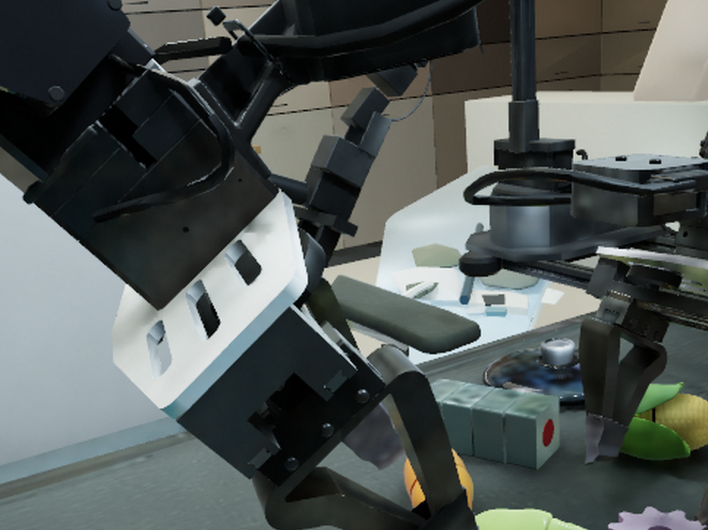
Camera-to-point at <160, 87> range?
224 mm
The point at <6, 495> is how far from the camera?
577 mm
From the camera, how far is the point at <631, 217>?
375 mm
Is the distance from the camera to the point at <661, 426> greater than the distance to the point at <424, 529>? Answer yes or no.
Yes
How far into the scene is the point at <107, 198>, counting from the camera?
228 mm
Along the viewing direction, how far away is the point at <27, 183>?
233 mm
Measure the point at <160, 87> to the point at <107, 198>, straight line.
31 mm
